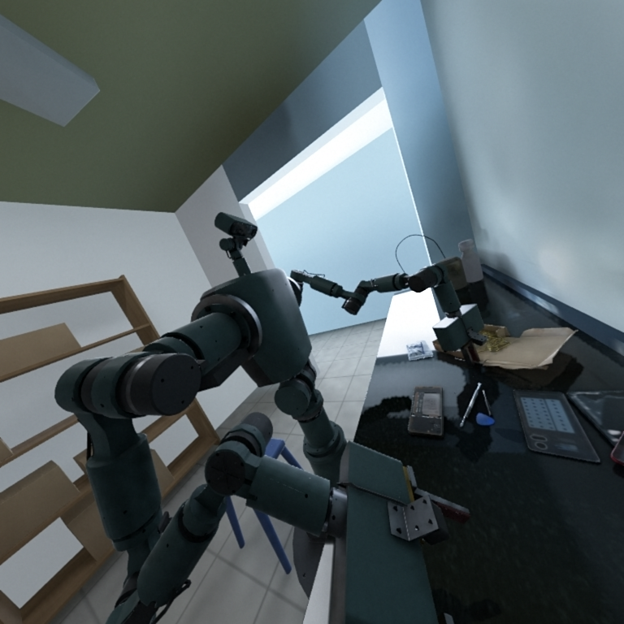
### How far is the bottle at (x=474, y=275) from where the picture was taken? I need it in centimetres. Number only.
119

### Okay, the black phone at (x=610, y=419) versus the cardboard box at (x=531, y=355): which one's closer to the camera?
black phone

### Is it the case that the point at (x=517, y=592) lies farther from the camera than the phone back cover at (x=550, y=409)? Return a boolean.
False

### I need the actual distance from the open phone at (x=420, y=423) to the black phone at (x=610, y=419), not the on-screen one. I need it in centimetres. Number only.
30

### How much is the distance from the bottle at (x=474, y=275) to the phone back cover at (x=550, y=409)? I need it in centimetres. Number only.
101

